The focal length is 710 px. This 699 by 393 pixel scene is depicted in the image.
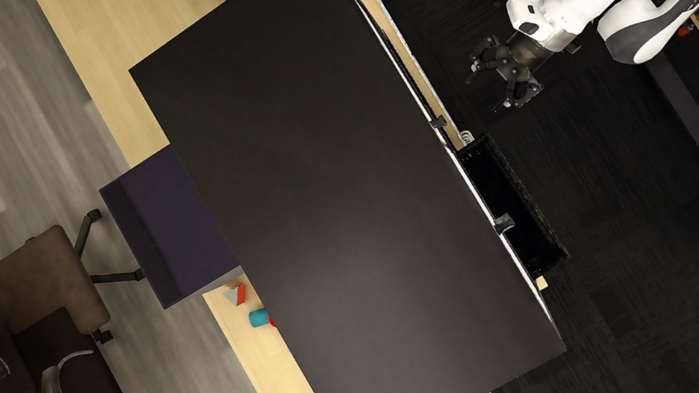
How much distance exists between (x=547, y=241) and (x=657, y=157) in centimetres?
104.7

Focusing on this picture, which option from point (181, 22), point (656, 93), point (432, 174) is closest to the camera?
point (432, 174)

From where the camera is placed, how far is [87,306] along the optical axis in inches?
99.05

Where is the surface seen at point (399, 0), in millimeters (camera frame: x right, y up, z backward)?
(194, 756, -2745)

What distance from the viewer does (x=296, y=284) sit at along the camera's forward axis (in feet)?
3.839

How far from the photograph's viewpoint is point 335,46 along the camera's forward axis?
114.5 cm

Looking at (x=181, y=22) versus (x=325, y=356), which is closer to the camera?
(x=325, y=356)

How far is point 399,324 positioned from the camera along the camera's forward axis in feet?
3.736

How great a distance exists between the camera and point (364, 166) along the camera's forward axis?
1.141 metres

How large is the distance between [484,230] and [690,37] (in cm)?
186.5

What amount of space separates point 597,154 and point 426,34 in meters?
0.778

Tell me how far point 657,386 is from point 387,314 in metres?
1.884

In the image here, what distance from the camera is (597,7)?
117.2 centimetres

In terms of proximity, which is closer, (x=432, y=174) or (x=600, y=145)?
(x=432, y=174)

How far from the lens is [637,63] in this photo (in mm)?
1228

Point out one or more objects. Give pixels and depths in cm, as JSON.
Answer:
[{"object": "black cabinet", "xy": [308, 190], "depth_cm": 116.1}]

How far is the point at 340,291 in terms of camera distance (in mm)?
1156

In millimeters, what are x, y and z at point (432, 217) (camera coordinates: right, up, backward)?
(130, -32, -1123)
